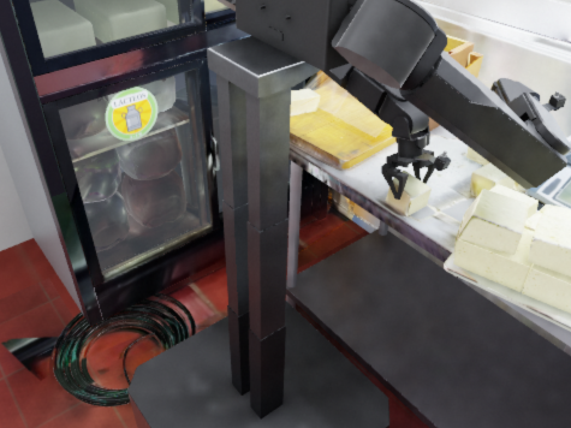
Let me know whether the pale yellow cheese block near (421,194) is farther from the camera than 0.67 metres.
Yes
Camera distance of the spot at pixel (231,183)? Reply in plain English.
Estimated at 1.13 metres.
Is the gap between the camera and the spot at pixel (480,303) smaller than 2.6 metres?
Yes
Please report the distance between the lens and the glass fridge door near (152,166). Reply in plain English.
I'd estimate 1.84 metres.
